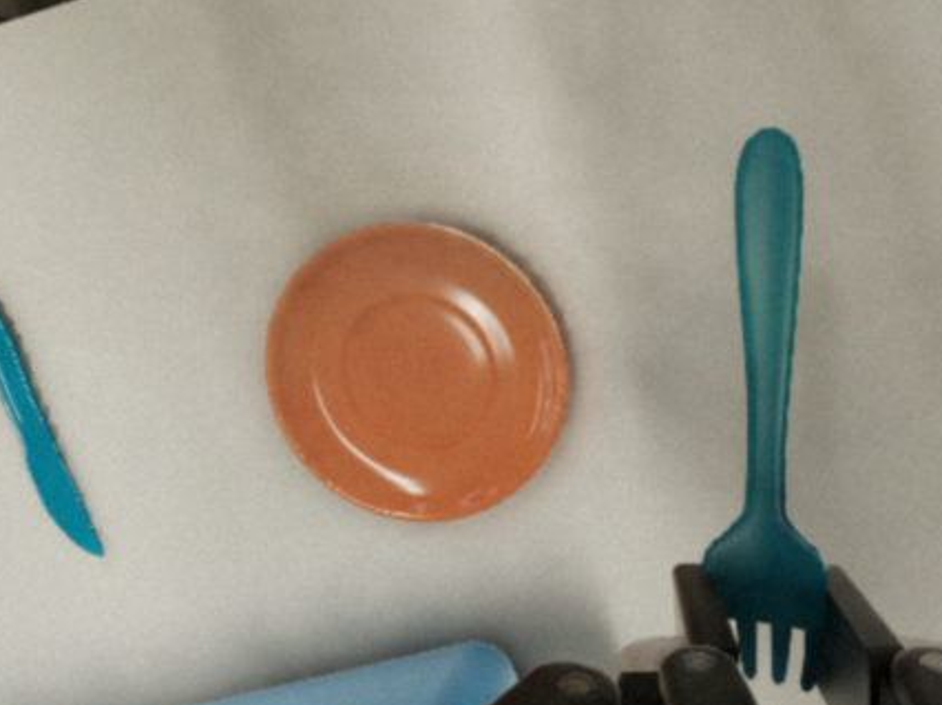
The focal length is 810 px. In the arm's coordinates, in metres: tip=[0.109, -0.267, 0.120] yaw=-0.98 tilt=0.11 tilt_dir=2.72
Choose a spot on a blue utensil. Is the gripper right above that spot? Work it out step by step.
Blue utensil: at (23, 407)
Going straight down, the gripper lands at: (721, 453)
Offset right in the image ≈ -0.242 m
Offset up in the image ≈ 0.014 m
Image right, in the arm's axes = (cos(yaw), sin(yaw)) = (cos(-0.98), sin(-0.98)) = (0.557, -0.830)
Image up, in the arm's axes = (-sin(yaw), cos(yaw)) = (0.830, 0.557)
Move = offset right × image right + offset up × image up = -0.242 × (0.557, -0.830) + 0.014 × (0.830, 0.557) = (-0.123, 0.209) m
Goal = tip + move = (0.109, -0.267) + (-0.123, 0.209) = (-0.014, -0.058) m
Length of the move = √((-0.123)² + 0.209²) = 0.243 m
Lined up (within 0.02 m)? 0.243 ≥ 0.02, so no
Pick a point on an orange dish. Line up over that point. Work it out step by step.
Orange dish: at (363, 385)
Going straight down, the gripper lands at: (721, 453)
Offset right in the image ≈ -0.116 m
Offset up in the image ≈ 0.023 m
Image right, in the arm's axes = (cos(yaw), sin(yaw)) = (cos(-0.98), sin(-0.98)) = (0.557, -0.830)
Image up, in the arm's axes = (-sin(yaw), cos(yaw)) = (0.830, 0.557)
Move = offset right × image right + offset up × image up = -0.116 × (0.557, -0.830) + 0.023 × (0.830, 0.557) = (-0.046, 0.109) m
Goal = tip + move = (0.109, -0.267) + (-0.046, 0.109) = (0.063, -0.158) m
Length of the move = √((-0.046)² + 0.109²) = 0.118 m
Lined up to begin with (within 0.02 m)? 0.118 ≥ 0.02, so no
